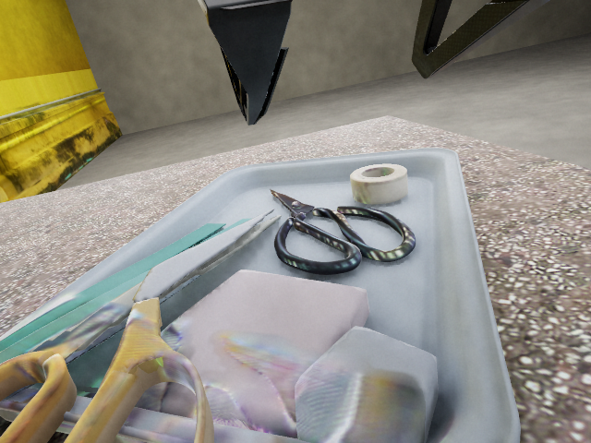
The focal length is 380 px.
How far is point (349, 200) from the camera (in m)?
0.297
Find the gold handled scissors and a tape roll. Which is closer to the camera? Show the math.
Gold handled scissors: pixel (142, 339), depth ≈ 13.3 cm
Tape roll: pixel (395, 185), depth ≈ 27.1 cm
Compare the depths: 13.3 < 27.1
Closer: gold handled scissors
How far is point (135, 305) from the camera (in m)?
0.152
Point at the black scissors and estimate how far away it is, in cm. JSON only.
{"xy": [288, 258], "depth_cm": 21.6}
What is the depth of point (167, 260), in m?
0.189
